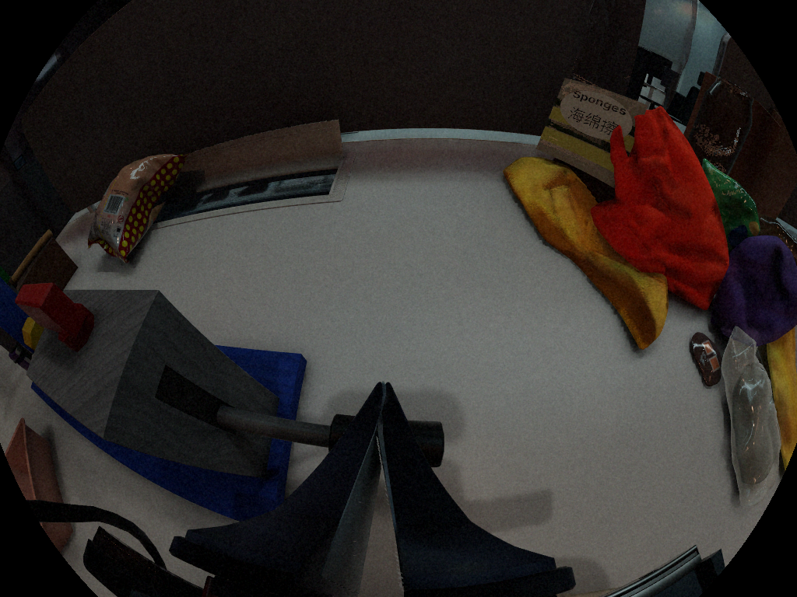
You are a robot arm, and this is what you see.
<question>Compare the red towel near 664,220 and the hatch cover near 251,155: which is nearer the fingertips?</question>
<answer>the red towel</answer>
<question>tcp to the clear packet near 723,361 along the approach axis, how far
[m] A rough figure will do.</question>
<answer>0.03 meters</answer>
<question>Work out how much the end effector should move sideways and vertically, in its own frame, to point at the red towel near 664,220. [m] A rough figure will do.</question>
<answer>0.23 meters to the right, then 0.06 meters up</answer>
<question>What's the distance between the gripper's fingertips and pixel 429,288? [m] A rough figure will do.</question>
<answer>0.13 meters</answer>
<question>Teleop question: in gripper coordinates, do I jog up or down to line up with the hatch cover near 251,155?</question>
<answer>up</answer>
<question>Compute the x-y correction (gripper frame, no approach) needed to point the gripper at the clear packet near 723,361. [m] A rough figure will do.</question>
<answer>0.29 meters to the right, then 0.03 meters down</answer>
